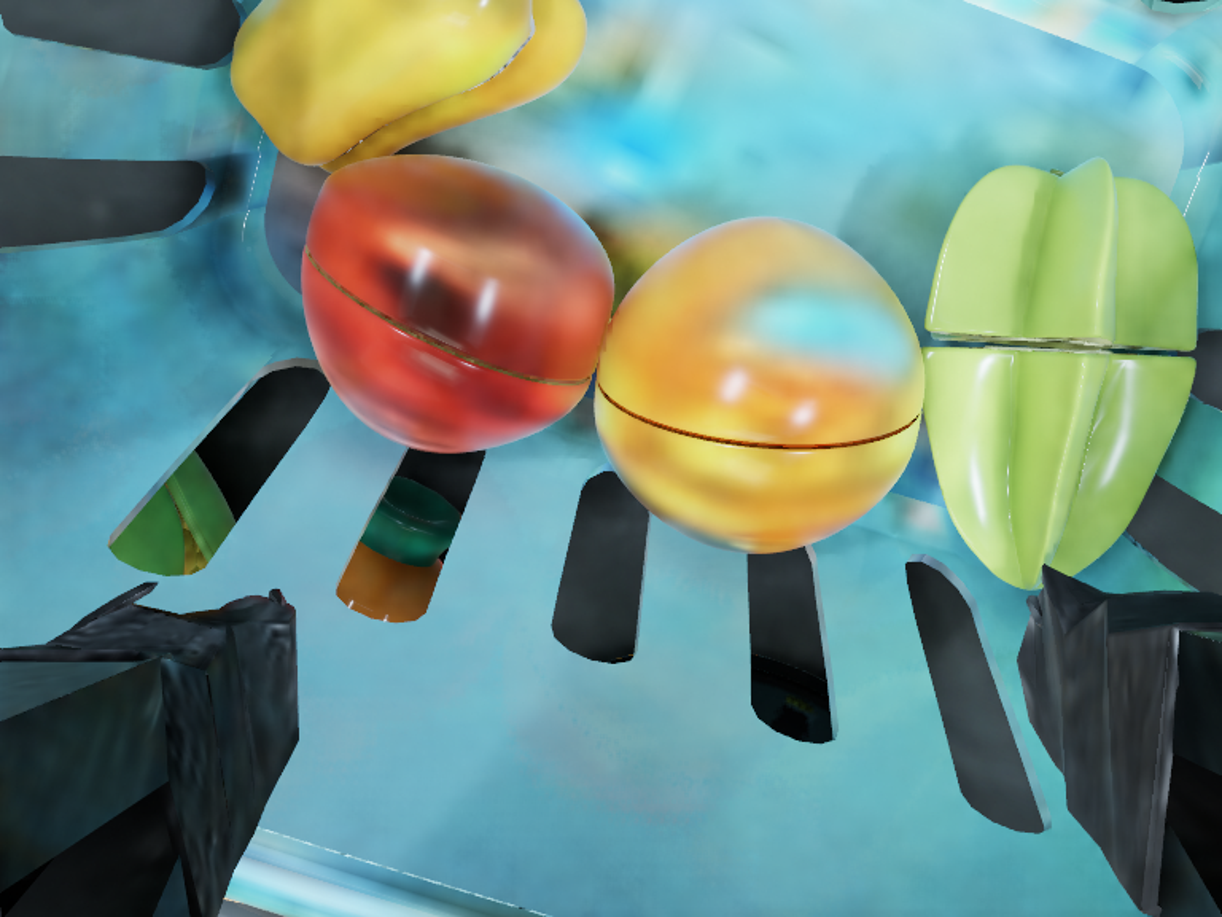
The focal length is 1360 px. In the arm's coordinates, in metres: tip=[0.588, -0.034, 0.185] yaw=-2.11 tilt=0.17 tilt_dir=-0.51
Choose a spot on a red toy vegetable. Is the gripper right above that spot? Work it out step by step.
Red toy vegetable: at (503, 253)
Going straight down, the gripper lands at: (643, 412)
Error right in the image ≈ -0.023 m
Error up in the image ≈ 0.026 m
Image right, in the arm's axes = (cos(yaw), sin(yaw)) = (cos(-2.11), sin(-2.11)) = (-0.513, -0.858)
Image up, in the arm's axes = (-sin(yaw), cos(yaw)) = (0.858, -0.513)
Move = error right × image right + error up × image up = -0.023 × (-0.513, -0.858) + 0.026 × (0.858, -0.513) = (0.034, 0.006) m
Goal = tip + move = (0.588, -0.034) + (0.034, 0.006) = (0.622, -0.028) m
Length of the move = √(0.034² + 0.006²) = 0.035 m
Lined up (within 0.02 m)? 0.035 ≥ 0.02, so no
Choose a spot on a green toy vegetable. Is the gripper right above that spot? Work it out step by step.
Green toy vegetable: at (1025, 260)
Going straight down, the gripper lands at: (643, 412)
Error right in the image ≈ 0.067 m
Error up in the image ≈ 0.023 m
Image right, in the arm's axes = (cos(yaw), sin(yaw)) = (cos(-2.11), sin(-2.11)) = (-0.513, -0.858)
Image up, in the arm's axes = (-sin(yaw), cos(yaw)) = (0.858, -0.513)
Move = error right × image right + error up × image up = 0.067 × (-0.513, -0.858) + 0.023 × (0.858, -0.513) = (-0.015, -0.069) m
Goal = tip + move = (0.588, -0.034) + (-0.015, -0.069) = (0.573, -0.103) m
Length of the move = √((-0.015)² + (-0.069)²) = 0.071 m
Lined up (within 0.02 m)? 0.071 ≥ 0.02, so no
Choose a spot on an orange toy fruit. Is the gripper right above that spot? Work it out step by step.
Orange toy fruit: at (788, 478)
Going straight down, the gripper lands at: (643, 412)
Error right in the image ≈ 0.023 m
Error up in the image ≈ -0.009 m
Image right, in the arm's axes = (cos(yaw), sin(yaw)) = (cos(-2.11), sin(-2.11)) = (-0.513, -0.858)
Image up, in the arm's axes = (-sin(yaw), cos(yaw)) = (0.858, -0.513)
Move = error right × image right + error up × image up = 0.023 × (-0.513, -0.858) + (-0.009) × (0.858, -0.513) = (-0.020, -0.015) m
Goal = tip + move = (0.588, -0.034) + (-0.020, -0.015) = (0.568, -0.049) m
Length of the move = √((-0.020)² + (-0.015)²) = 0.025 m
Lined up (within 0.02 m)? 0.025 ≥ 0.02, so no
